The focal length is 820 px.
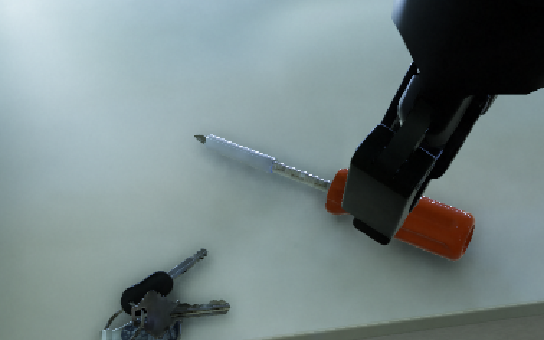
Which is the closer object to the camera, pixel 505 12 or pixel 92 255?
pixel 505 12

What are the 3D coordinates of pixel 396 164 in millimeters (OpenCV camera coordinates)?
(48, -2, 314)

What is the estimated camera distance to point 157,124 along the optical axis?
568mm

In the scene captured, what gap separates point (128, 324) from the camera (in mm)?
466

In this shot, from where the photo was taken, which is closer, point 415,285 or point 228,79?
point 415,285

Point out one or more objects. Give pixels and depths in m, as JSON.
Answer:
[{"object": "keys", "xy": [147, 330], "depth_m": 0.455}]

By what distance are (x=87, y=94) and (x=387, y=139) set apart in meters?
0.328

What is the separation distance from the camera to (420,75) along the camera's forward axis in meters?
0.314

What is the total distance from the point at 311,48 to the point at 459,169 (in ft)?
0.491

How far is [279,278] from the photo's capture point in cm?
48.1

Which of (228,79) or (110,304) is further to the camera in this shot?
(228,79)

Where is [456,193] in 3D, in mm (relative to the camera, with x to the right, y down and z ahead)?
(115, 15, 509)

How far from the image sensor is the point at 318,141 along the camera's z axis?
545 mm

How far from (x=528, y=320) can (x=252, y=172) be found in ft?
0.647

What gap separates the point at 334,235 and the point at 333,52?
15.9cm

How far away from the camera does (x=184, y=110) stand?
1.884 ft

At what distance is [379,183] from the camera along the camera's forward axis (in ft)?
1.041

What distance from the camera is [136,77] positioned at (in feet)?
1.966
